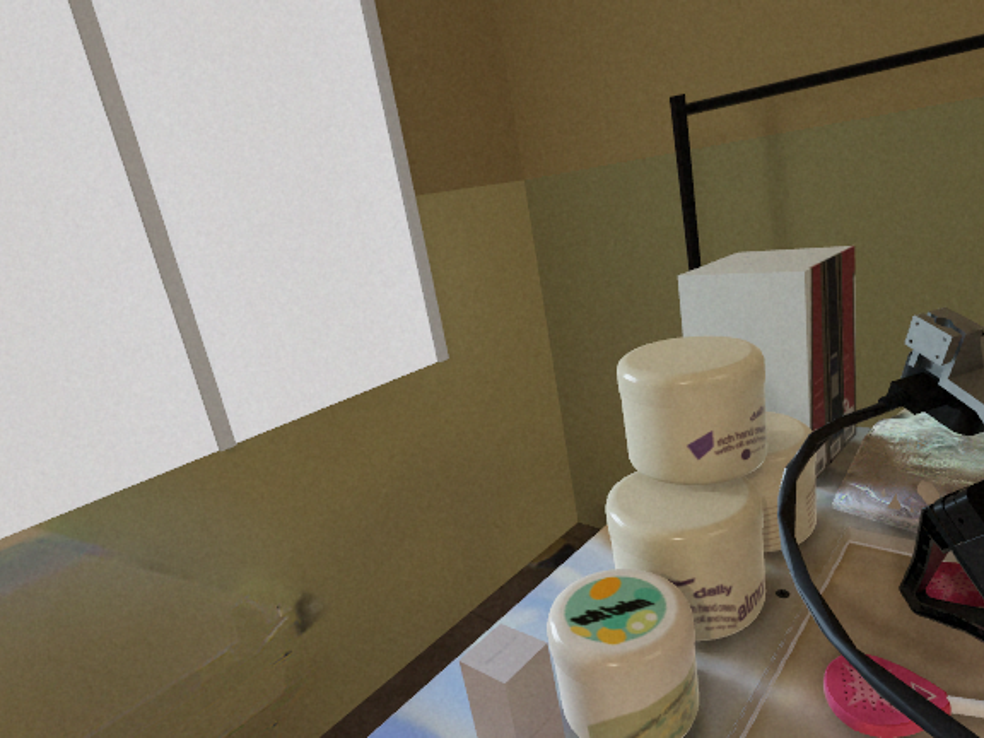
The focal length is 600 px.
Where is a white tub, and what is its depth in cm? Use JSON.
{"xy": [706, 405], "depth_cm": 34.4}
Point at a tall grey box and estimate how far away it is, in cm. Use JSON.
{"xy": [503, 682], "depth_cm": 22.9}
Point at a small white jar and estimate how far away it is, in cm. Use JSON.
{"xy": [646, 668], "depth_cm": 26.1}
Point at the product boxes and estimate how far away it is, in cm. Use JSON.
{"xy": [836, 337], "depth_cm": 48.7}
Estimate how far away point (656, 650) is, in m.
0.265
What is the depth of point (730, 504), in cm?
33.8
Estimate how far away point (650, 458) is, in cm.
37.2
